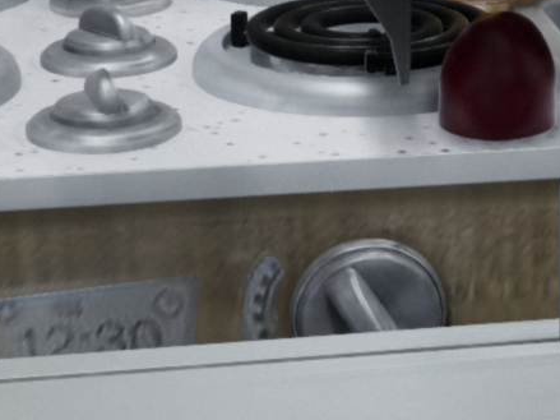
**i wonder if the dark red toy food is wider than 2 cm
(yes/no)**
yes

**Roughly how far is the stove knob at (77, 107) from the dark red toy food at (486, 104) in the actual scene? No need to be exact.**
14 cm

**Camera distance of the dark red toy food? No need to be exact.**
66 cm

